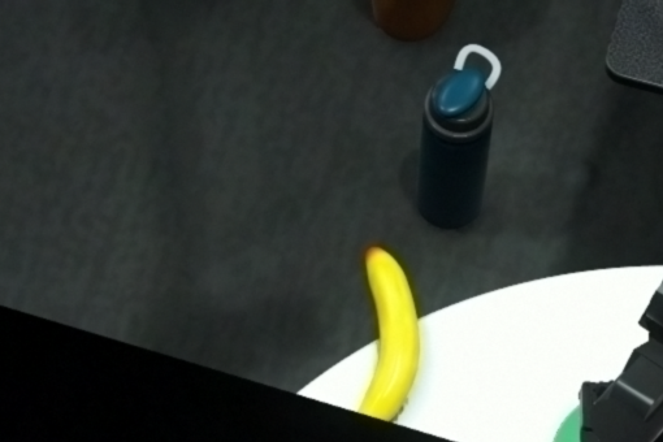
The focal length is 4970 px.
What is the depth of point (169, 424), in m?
2.308
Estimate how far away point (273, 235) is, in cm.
522.4
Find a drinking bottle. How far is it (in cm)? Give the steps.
Position in the image: (446, 156)
Endpoints: (421, 131), (489, 141)
Apparent span = √((489 − 421)² + (141 − 131)²) = 69 px
Real span ≈ 7.1 cm
Depth = focal length × real span ÷ apparent span = 4970 × 7.1 ÷ 69 = 511.4 cm
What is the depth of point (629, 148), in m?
5.296
